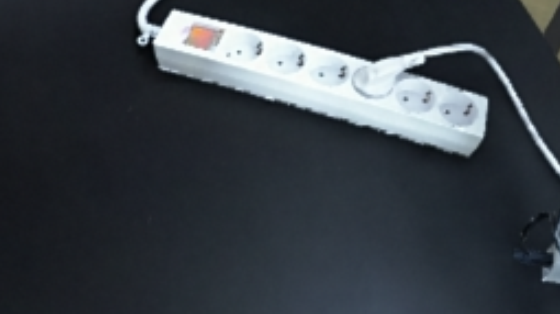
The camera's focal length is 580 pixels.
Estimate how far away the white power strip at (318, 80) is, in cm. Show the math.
Actual size ≈ 34.8 cm
Edge pixels: (143, 29), (485, 129)
Size in pixels = √((485 − 143)² + (129 − 29)²) = 356 px
Depth = focal length × actual size ÷ size in pixels = 580 × 34.8 ÷ 356 = 56.7 cm
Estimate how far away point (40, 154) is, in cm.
51.0
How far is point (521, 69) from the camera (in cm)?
59.4
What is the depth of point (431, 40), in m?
0.606
